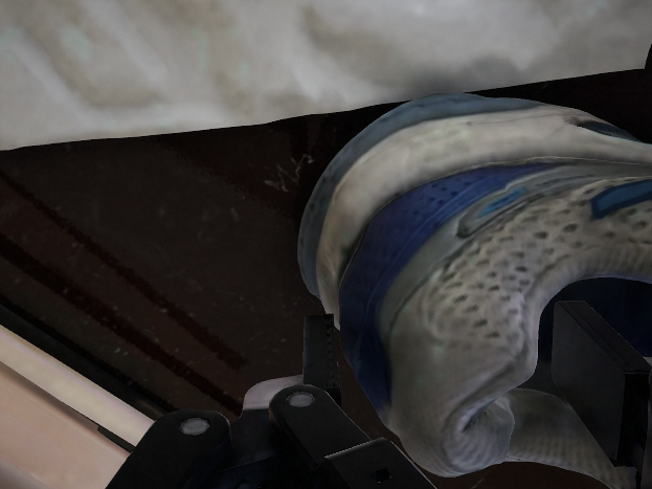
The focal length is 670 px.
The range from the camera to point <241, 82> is 20 cm.
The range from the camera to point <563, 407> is 18 cm.
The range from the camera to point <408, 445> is 15 cm.
